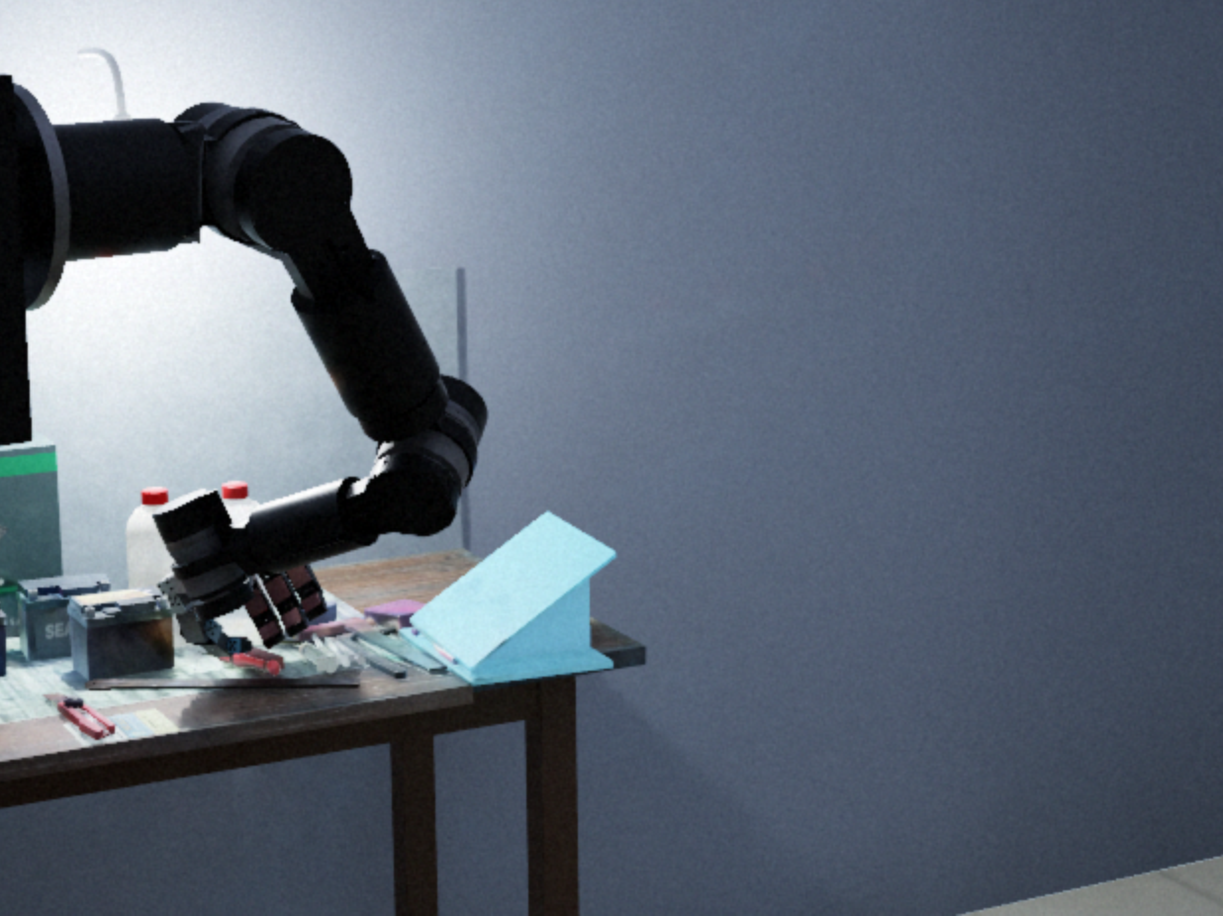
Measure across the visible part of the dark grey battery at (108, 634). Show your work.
True size ≈ 12.5 cm
Endpoints: (71, 639), (172, 626)
Apparent size = √((172 - 71)² + (639 - 626)²) = 102 px
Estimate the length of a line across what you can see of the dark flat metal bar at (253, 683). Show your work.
True size ≈ 33.4 cm
Endpoints: (85, 685), (360, 682)
Apparent size = √((360 - 85)² + (685 - 682)²) = 275 px
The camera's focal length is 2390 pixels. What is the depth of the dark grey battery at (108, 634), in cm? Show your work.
Depth = focal length · true size / apparent size = 2390 · 12.5 / 102 = 292.9 cm
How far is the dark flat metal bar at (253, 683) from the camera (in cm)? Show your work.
Depth = focal length · true size / apparent size = 2390 · 33.4 / 275 = 290.3 cm
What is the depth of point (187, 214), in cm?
231.3
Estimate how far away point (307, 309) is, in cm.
240.6
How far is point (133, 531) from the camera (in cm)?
303.3
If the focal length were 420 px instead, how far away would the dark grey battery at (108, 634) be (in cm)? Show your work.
Depth = focal length · true size / apparent size = 420 · 12.5 / 102 = 51.5 cm
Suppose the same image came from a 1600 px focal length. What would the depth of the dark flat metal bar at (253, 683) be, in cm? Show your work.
Depth = focal length · true size / apparent size = 1600 · 33.4 / 275 = 194.3 cm
